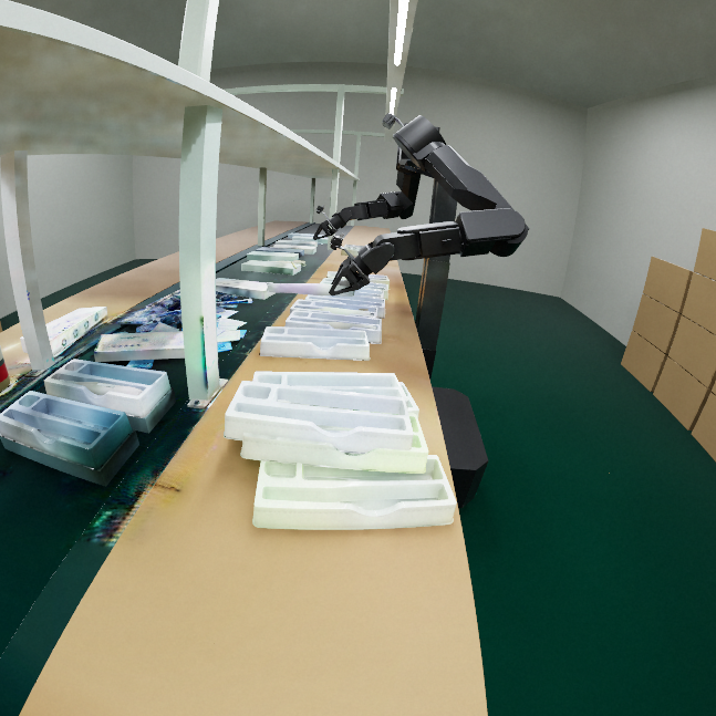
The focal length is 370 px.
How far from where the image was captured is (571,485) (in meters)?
1.566

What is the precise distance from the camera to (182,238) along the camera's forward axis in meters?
0.536

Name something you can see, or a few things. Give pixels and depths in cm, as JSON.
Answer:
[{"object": "white box", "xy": [65, 328], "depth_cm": 80.8}, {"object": "pale tray", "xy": [125, 403], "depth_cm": 54.3}]

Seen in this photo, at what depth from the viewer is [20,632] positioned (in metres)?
0.199

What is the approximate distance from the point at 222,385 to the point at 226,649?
1.689 ft

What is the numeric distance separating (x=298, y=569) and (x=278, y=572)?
23 millimetres

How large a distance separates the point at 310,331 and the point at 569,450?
66.13 inches

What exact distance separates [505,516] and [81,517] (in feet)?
4.883

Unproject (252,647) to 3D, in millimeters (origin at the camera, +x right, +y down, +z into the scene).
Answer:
(-98, 279, 274)

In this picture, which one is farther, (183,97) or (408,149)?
(408,149)

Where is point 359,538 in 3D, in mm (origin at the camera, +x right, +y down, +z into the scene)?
(3, 220, 421)

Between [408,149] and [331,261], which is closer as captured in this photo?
[408,149]

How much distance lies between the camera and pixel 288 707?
8.76 inches

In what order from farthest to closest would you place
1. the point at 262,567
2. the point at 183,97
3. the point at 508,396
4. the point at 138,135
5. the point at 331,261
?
the point at 508,396
the point at 331,261
the point at 138,135
the point at 183,97
the point at 262,567

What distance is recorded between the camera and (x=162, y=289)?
4.294ft

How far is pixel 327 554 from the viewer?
0.393 meters

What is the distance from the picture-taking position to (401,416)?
524mm

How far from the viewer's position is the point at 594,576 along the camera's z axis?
1.079m
